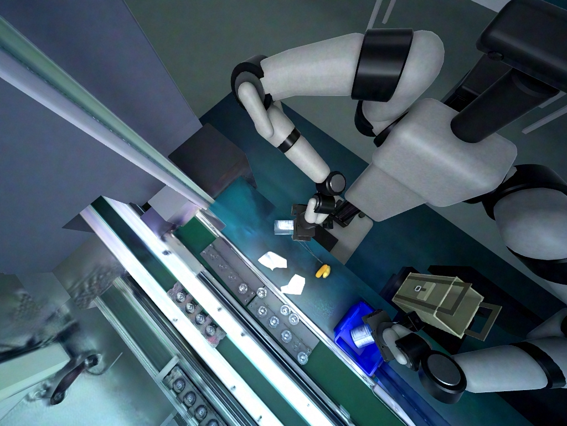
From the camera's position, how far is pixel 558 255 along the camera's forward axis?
0.239 metres

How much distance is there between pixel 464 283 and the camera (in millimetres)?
654

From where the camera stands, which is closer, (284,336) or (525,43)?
(525,43)

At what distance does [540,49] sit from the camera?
19.0 centimetres

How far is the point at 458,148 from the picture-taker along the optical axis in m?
0.302

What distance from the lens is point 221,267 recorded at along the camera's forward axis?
2.293ft

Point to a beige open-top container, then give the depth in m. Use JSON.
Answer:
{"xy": [431, 299], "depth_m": 0.731}

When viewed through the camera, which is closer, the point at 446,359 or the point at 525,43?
the point at 525,43

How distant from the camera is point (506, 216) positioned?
0.282 meters

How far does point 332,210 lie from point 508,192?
1.036 feet

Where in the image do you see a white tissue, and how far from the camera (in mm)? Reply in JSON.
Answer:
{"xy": [272, 259], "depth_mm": 716}

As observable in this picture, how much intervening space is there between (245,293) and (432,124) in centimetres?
70.3

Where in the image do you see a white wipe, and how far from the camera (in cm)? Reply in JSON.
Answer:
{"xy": [298, 282], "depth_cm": 69.5}

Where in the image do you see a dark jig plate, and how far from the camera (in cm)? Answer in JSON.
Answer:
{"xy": [302, 337], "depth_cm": 63.7}

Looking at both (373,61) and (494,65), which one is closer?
(373,61)

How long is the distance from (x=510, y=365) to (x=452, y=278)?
1.611 ft

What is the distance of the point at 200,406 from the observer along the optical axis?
0.588 m

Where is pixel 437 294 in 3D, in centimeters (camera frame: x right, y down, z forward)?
(62.1, 32.8, 72.4)

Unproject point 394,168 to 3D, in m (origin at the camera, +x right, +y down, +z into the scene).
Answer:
(0.241, -0.095, 0.388)

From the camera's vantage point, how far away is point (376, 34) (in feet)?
0.807

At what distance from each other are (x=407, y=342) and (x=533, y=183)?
372 millimetres
